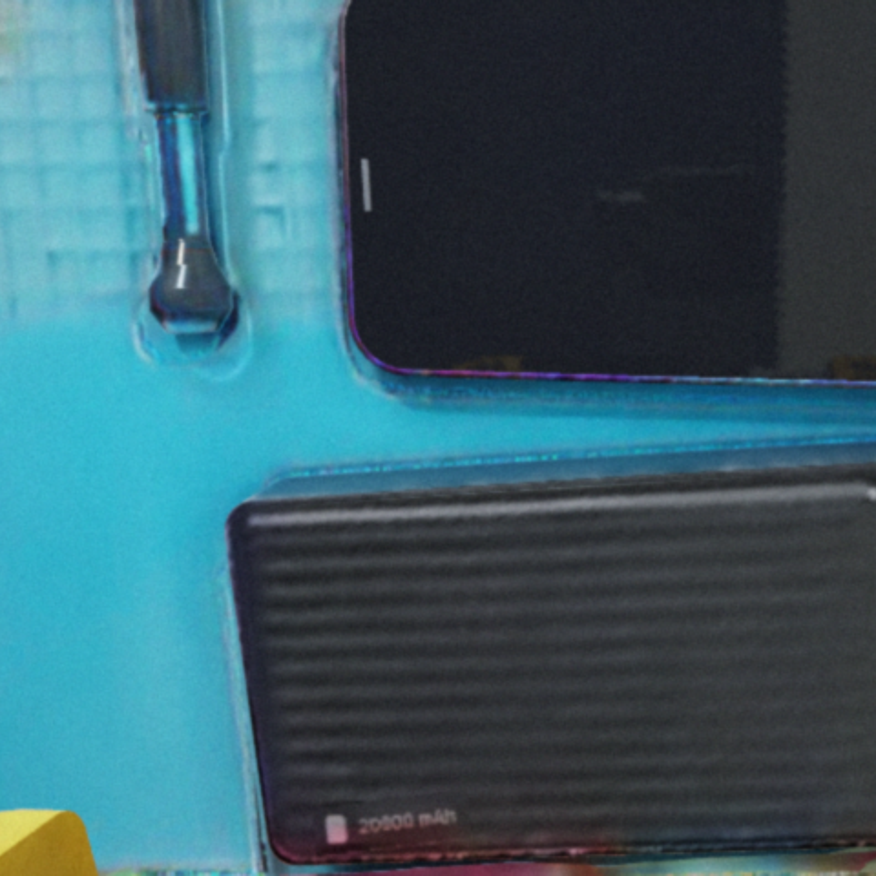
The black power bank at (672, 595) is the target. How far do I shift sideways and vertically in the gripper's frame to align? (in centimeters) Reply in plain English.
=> In the gripper frame, pointing the fingers straight at the black power bank at (672, 595) calls for a shift of 0.1 cm to the right and 4.0 cm down.
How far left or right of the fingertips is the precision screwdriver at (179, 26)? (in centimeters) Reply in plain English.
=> To be in line with the precision screwdriver at (179, 26), the fingertips should slide 8.3 cm to the left.
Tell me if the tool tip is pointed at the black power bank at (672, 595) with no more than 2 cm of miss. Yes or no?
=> no
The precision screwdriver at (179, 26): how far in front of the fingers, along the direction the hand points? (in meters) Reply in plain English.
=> Counting only the direction the gripper points, the precision screwdriver at (179, 26) is ahead of the jaw tips by 0.141 m.
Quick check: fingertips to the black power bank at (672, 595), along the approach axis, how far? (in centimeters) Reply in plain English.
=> For the fingertips to be even with the black power bank at (672, 595), the arm must advance 9.7 cm.
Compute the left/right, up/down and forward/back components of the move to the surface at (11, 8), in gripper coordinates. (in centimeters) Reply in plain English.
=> In the tool frame, the offset from the fingertips to the surface at (11, 8) is 11.7 cm to the left, 4.1 cm up and 15.2 cm forward.
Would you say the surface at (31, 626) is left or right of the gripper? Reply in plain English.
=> Horizontally, the surface at (31, 626) is offset from the gripper to the left.
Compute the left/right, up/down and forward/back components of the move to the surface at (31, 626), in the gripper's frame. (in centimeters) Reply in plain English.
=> The fingertips will meet the surface at (31, 626) after a gripper-frame move of 12.0 cm to the left, 6.6 cm down and 11.8 cm forward.
